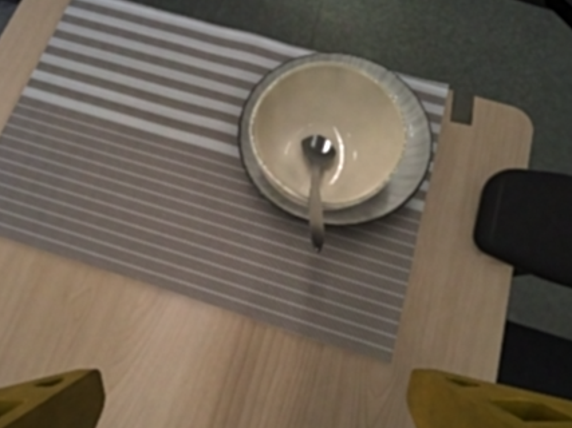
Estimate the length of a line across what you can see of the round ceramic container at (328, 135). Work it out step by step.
Physical span ≈ 12.1 cm
Edge pixels: (274, 81), (381, 188)
Span in pixels = √((381 - 274)² + (188 - 81)²) = 151 px
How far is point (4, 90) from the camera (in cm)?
32.6
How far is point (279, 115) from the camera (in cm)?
26.6
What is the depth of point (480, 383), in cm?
7.6
